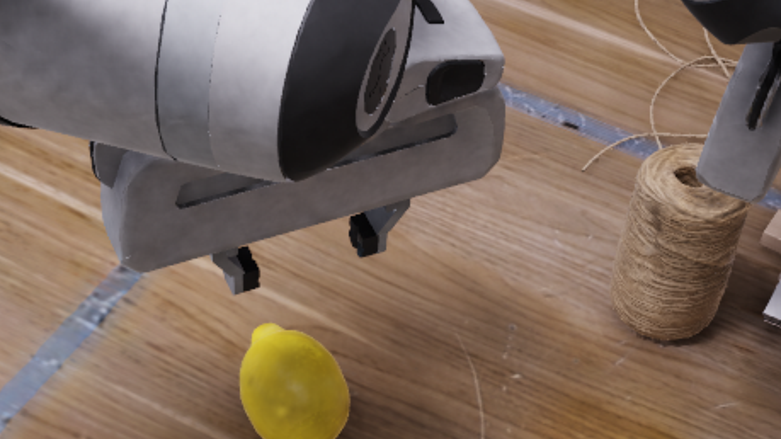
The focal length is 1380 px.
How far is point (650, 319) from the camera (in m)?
0.849
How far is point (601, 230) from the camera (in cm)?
92.0
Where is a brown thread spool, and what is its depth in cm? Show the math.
Location: (691, 220)
Edge pixels: (623, 224), (734, 259)
Apparent size = √((734 - 623)² + (259 - 224)²) = 116 px
True size ≈ 6.9 cm
Depth = focal length × true size / apparent size = 1380 × 6.9 / 116 = 82.1 cm
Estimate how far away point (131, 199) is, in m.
0.622
